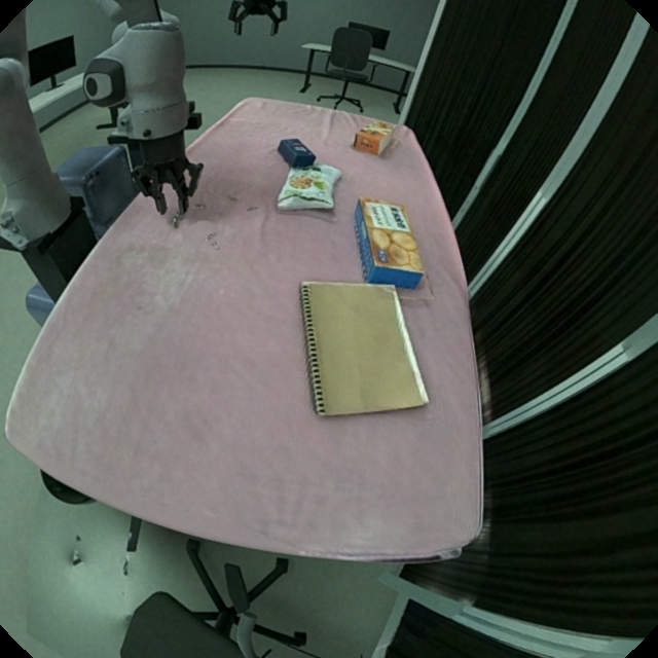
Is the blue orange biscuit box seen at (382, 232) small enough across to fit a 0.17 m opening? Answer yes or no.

yes

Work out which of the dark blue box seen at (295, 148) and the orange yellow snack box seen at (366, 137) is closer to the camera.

The dark blue box is closer to the camera.

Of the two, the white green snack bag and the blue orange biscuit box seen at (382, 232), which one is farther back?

the white green snack bag

